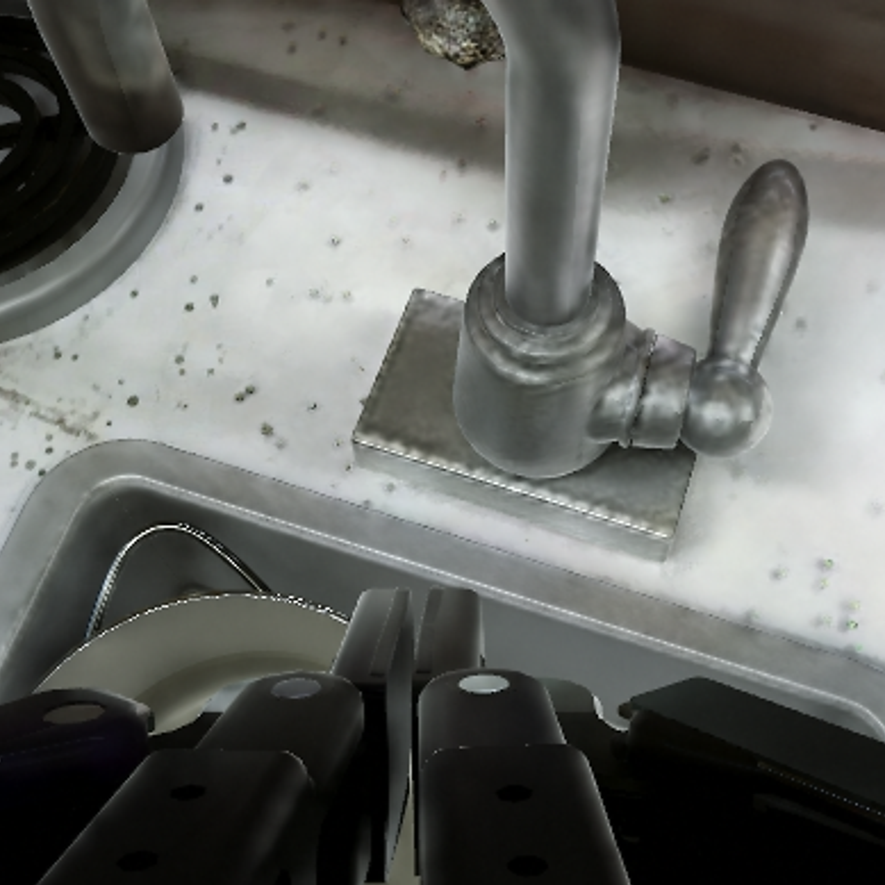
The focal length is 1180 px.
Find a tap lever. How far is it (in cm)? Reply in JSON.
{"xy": [776, 219], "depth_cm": 28.9}
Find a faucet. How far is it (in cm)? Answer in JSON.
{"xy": [565, 208], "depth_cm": 22.2}
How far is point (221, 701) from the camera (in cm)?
11.8
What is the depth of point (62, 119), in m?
0.357
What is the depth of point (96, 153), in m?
0.352
